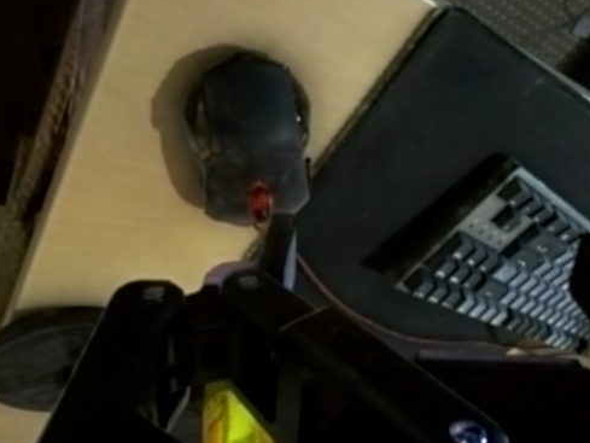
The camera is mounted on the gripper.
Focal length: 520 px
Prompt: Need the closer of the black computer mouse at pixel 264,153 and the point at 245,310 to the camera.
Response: the point at 245,310

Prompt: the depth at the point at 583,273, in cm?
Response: 14.6 centimetres

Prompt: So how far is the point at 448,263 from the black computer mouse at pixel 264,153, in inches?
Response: 7.3 inches

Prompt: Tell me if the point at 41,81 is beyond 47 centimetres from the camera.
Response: yes

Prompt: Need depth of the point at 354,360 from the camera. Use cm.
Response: 8.3 centimetres

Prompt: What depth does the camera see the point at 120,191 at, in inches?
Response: 12.5 inches

